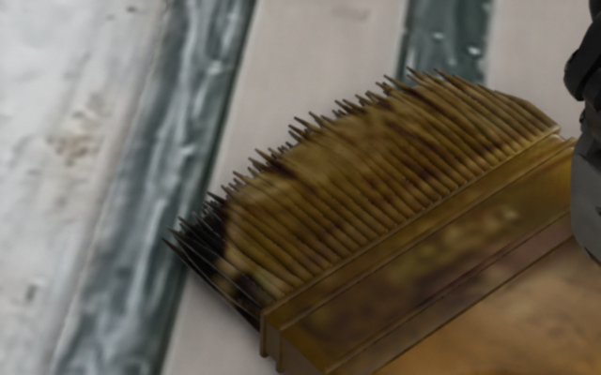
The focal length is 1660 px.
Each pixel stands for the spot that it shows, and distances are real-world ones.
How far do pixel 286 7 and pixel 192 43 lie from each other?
3.2 centimetres

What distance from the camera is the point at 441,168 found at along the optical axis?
415mm

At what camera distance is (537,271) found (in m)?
0.396

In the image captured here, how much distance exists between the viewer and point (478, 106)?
43.3cm

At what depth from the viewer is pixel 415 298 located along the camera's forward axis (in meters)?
0.387

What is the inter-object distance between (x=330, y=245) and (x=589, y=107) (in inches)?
4.18

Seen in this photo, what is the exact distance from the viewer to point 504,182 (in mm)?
414

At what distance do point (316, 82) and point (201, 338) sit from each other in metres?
0.095

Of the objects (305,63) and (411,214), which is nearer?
(411,214)

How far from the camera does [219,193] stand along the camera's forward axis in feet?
1.430

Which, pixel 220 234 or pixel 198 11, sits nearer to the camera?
pixel 220 234

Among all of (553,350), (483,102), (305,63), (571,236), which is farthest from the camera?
(305,63)

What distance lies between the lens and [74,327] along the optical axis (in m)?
0.408

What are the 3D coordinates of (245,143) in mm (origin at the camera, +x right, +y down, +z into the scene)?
(-15, -12, 450)

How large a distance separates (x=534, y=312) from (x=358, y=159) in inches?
2.42

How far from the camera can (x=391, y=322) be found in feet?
1.253

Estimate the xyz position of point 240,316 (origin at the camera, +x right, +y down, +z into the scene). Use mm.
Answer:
(-15, 32, 405)

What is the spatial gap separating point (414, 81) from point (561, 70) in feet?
0.164

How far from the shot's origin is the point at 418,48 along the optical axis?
18.70 inches

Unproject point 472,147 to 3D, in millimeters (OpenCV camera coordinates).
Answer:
(44, -10, 421)

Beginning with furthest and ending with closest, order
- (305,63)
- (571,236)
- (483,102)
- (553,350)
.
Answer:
1. (305,63)
2. (483,102)
3. (571,236)
4. (553,350)

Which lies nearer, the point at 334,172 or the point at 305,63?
the point at 334,172

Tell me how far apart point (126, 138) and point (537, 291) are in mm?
132
